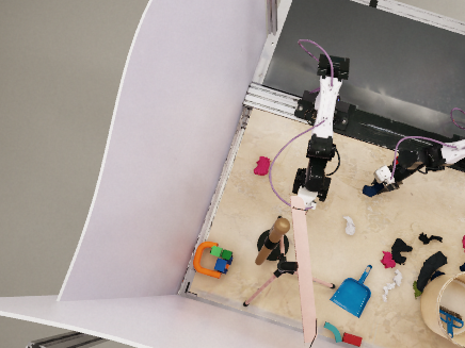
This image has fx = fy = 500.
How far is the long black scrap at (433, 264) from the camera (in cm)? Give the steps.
Physical span ≈ 14.3 cm
Edges: (417, 283), (443, 254)
Span in the image = √((443 − 417)² + (283 − 254)²) = 39 px
Depth = focal length × physical span ÷ span in the image = 500 × 14.3 ÷ 39 = 183.3 cm
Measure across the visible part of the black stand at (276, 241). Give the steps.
Physical span ≈ 11.0 cm
Edges: (258, 240), (288, 242)
Span in the image = √((288 − 258)² + (242 − 240)²) = 30 px
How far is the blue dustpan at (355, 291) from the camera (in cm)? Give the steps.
Physical span ≈ 17.7 cm
Edges: (344, 309), (372, 267)
Span in the image = √((372 − 344)² + (309 − 267)²) = 50 px
Depth = focal length × physical span ÷ span in the image = 500 × 17.7 ÷ 50 = 177.0 cm
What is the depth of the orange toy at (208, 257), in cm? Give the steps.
Physical span ≈ 12.4 cm
Edges: (195, 253), (229, 264)
Span in the image = √((229 − 195)² + (264 − 253)²) = 36 px
Depth = focal length × physical span ÷ span in the image = 500 × 12.4 ÷ 36 = 172.2 cm
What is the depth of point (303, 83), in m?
1.883
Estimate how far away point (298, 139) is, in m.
1.847
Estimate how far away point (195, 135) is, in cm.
139.9
